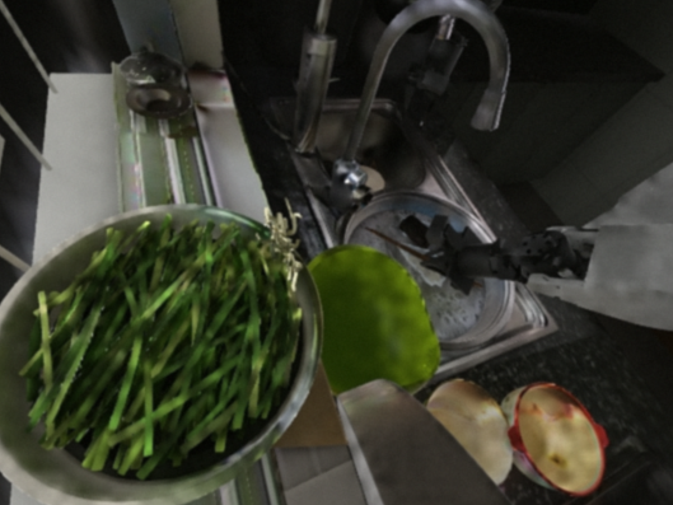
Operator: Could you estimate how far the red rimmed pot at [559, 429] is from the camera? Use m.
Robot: 0.41 metres
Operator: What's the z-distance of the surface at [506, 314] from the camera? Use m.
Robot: 0.52 metres
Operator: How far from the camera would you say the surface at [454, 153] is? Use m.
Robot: 0.76 metres
